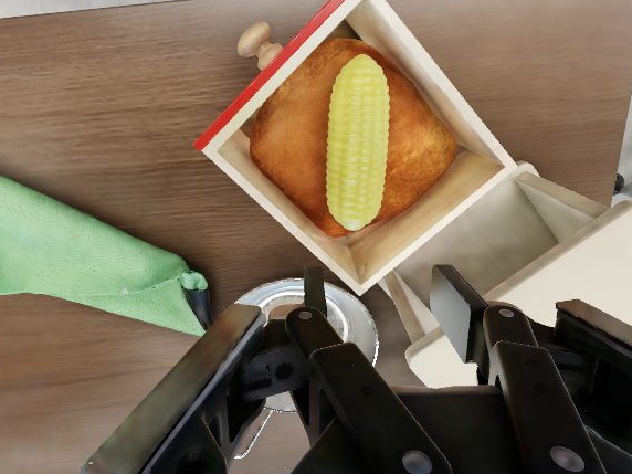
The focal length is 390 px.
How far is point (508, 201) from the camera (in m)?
0.300
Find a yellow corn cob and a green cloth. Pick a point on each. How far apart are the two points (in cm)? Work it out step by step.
Yellow corn cob: pixel (355, 130), depth ≈ 19.5 cm
Green cloth: pixel (33, 249), depth ≈ 29.9 cm
Gap in the image plane ≈ 24.4 cm
Depth gap = 29.9 - 19.5 = 10.4 cm
Distance = sqrt(gap in the image plane^2 + depth gap^2) = sqrt(24.4^2 + 10.4^2) = 26.5 cm
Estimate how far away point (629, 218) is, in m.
0.197
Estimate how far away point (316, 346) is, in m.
0.103
